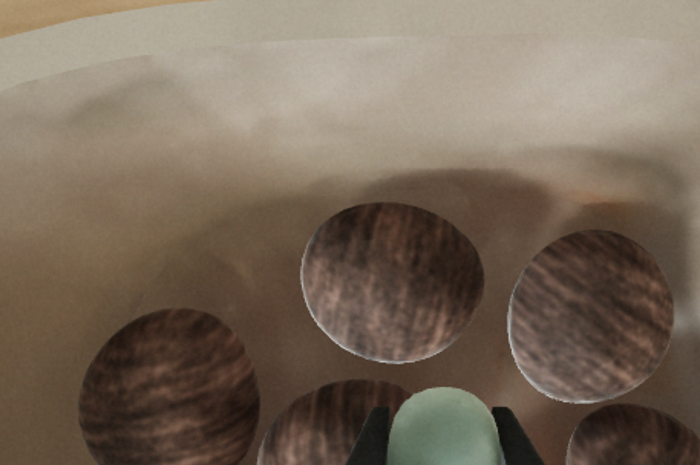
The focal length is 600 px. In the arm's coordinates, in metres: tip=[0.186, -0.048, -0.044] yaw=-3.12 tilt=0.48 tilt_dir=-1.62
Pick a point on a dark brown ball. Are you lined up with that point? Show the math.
Dark brown ball: pixel (160, 416)
Going straight down, the gripper lands at: (428, 356)
Offset right in the picture ≈ -0.062 m
Offset up in the picture ≈ -0.009 m
Picture right, in the arm's axes = (cos(yaw), sin(yaw)) = (cos(-3.12), sin(-3.12)) = (-1.000, -0.022)
Picture up, in the arm's axes = (-sin(yaw), cos(yaw)) = (0.022, -1.000)
Move = offset right * picture right + offset up * picture up = -0.062 * (-1.000, -0.022) + (-0.009) * (0.022, -1.000) = (0.062, 0.010) m
Goal = tip + move = (0.186, -0.048) + (0.062, 0.010) = (0.248, -0.038) m
Length of the move = sqrt(0.062^2 + 0.010^2) = 0.063 m
Lined up (within 0.02 m)? 0.063 >= 0.02, so no
